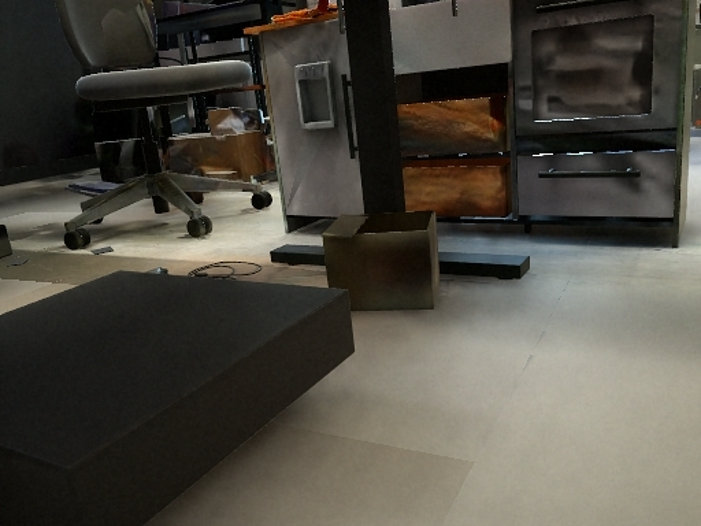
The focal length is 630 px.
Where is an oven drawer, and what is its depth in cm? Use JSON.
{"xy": [566, 180], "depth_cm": 138.7}
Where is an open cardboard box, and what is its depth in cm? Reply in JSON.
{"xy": [367, 249], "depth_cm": 110.7}
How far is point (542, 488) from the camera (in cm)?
61.5
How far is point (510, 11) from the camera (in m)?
1.33
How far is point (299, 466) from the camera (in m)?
0.69
